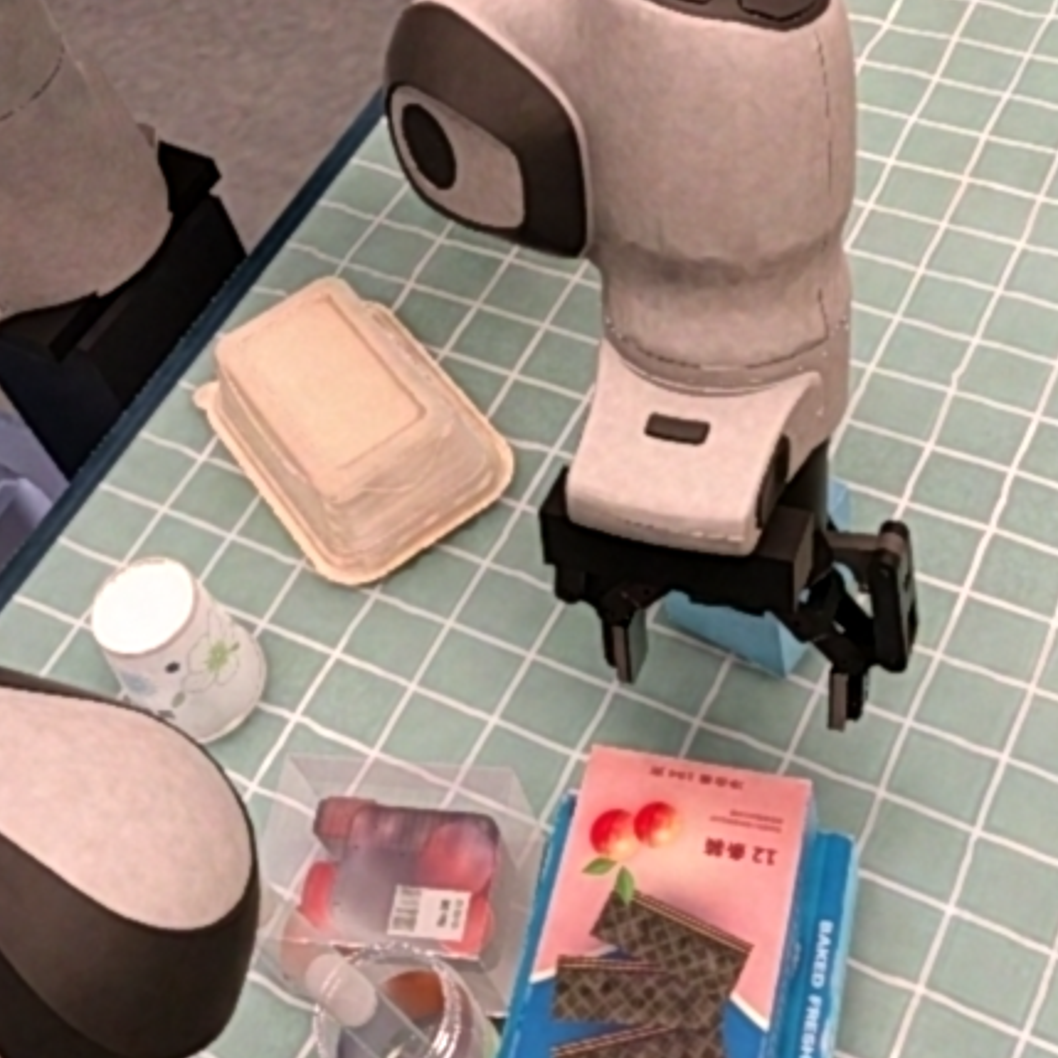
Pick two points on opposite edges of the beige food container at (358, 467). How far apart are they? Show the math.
Physical size ≈ 11.2 cm
Edges: (266, 480), (424, 363)
Size in pixels = √((424 - 266)² + (480 - 363)²) = 197 px
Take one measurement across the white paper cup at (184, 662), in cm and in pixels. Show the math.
Physical size ≈ 10.2 cm
Edges: (106, 581), (241, 721)
Size in pixels = √((241 - 106)² + (721 - 581)²) = 194 px
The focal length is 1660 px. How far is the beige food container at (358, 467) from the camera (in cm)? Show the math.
Distance from the camera = focal length · physical size / size in pixels = 1660 · 11.2 / 197 = 94.4 cm
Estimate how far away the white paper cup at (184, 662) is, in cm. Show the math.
Distance from the camera = focal length · physical size / size in pixels = 1660 · 10.2 / 194 = 87.3 cm
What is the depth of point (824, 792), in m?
0.79
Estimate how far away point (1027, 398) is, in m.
0.92
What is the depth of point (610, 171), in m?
0.53
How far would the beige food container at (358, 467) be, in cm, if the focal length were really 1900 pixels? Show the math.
Distance from the camera = focal length · physical size / size in pixels = 1900 · 11.2 / 197 = 108.0 cm
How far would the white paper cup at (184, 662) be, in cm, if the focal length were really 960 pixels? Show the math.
Distance from the camera = focal length · physical size / size in pixels = 960 · 10.2 / 194 = 50.5 cm
